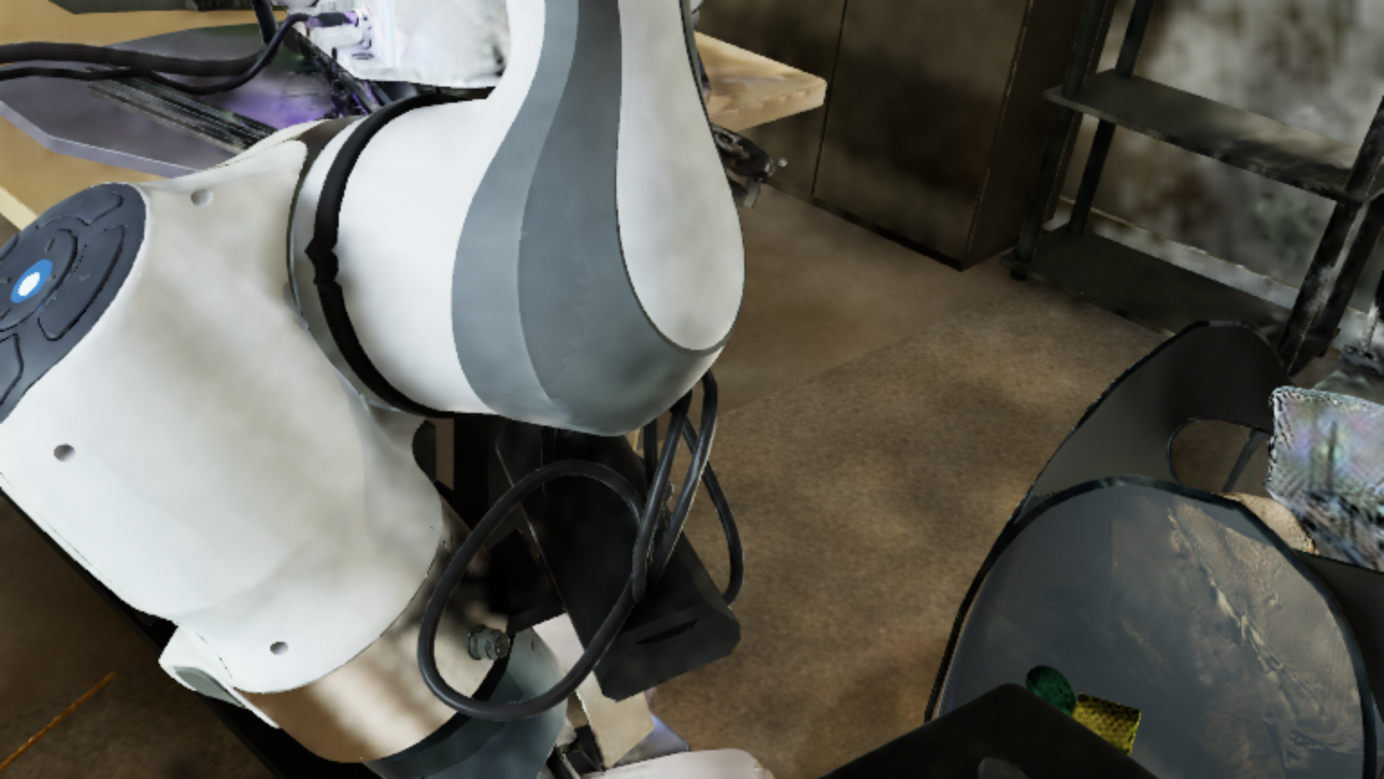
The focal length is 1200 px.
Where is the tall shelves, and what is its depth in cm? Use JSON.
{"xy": [1365, 184], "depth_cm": 202.0}
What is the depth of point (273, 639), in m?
0.343
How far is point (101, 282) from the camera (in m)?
0.286
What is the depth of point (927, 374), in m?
2.169
